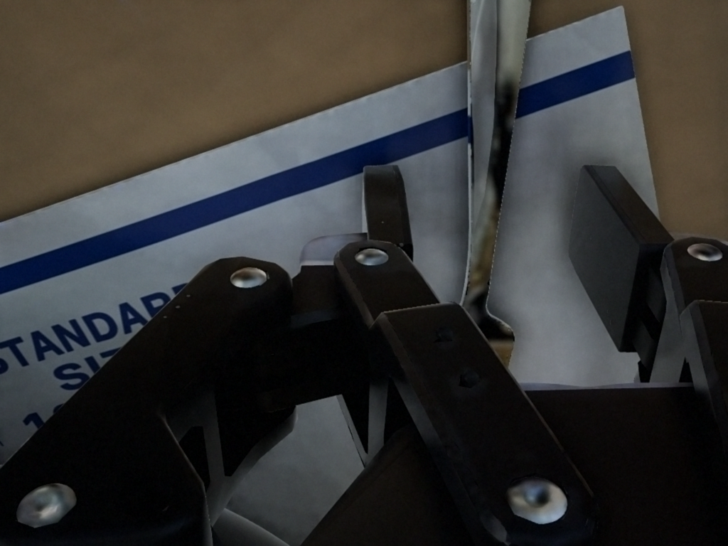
Prompt: Say the depth of the silver fork at [503, 32]. (Unit: centimeters) Number only.
Response: 15.5

Prompt: Could you estimate how much farther the spot at [269, 49] is from the camera than the spot at [626, 217]? (Unit: centimeters) Number only.
Response: 2.3

Prompt: From where this photo was taken, how far away is the spot at [338, 342]? (Unit: centimeters) Number only.
Response: 12.4

Prompt: How far away does the spot at [82, 31] sit from the point where this was shot? (Unit: centimeters) Number only.
Response: 16.5

Prompt: What's the z-distance of the spot at [594, 225] from the camera? (Unit: centimeters) Number only.
Response: 15.9

Prompt: I'm checking: the spot at [80, 79] further than 11 cm from the camera? (yes/no)
Response: Yes

Prompt: Is the spot at [675, 139] in excess of 7 cm from the lens? (yes/no)
Response: Yes

Prompt: In three-dimensional space, how far apart are the silver fork at [503, 32] and the spot at [82, 31]? (Unit: centimeters) Number only.
Response: 8.3

